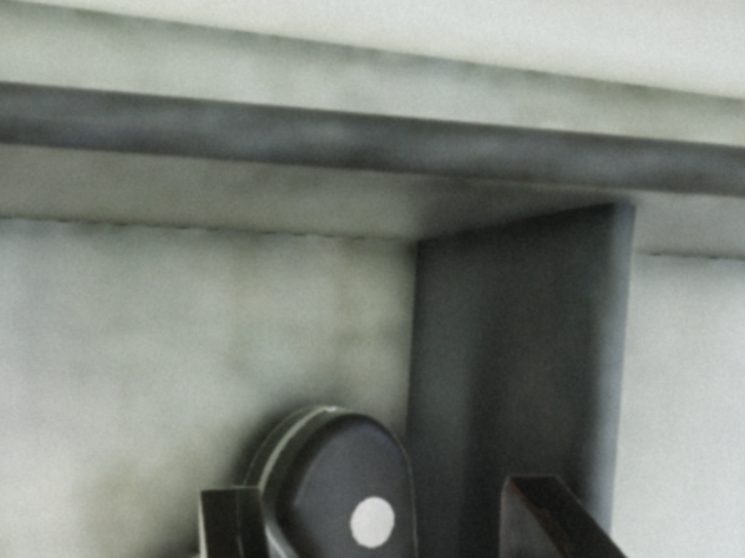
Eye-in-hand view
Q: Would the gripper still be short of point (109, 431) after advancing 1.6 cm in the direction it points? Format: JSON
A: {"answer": true}
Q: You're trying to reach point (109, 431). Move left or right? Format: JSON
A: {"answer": "left"}
